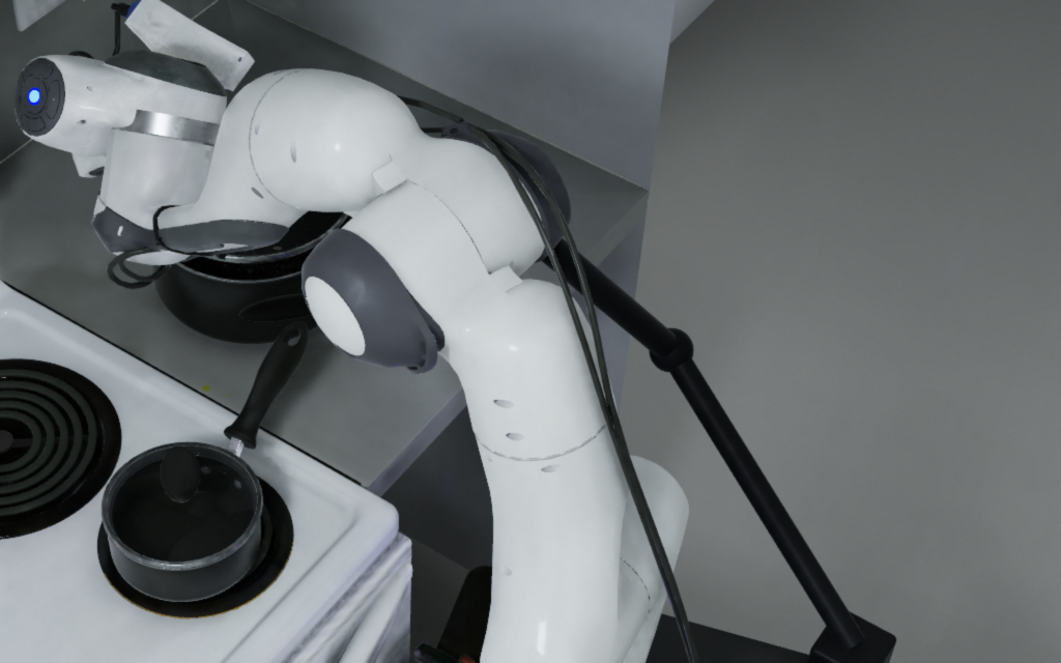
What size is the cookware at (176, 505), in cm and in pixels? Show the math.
True size ≈ 15.0 cm
Edge pixels: (101, 505), (262, 505)
Size in pixels = 262 − 101 = 161 px
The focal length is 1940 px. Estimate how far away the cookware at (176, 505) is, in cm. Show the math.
Depth = focal length × true size ÷ size in pixels = 1940 × 15.0 ÷ 161 = 180.7 cm
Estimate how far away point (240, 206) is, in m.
1.547
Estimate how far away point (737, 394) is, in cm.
331.5
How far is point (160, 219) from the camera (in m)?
1.653
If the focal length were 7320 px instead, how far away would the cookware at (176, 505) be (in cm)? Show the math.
Depth = focal length × true size ÷ size in pixels = 7320 × 15.0 ÷ 161 = 682.0 cm
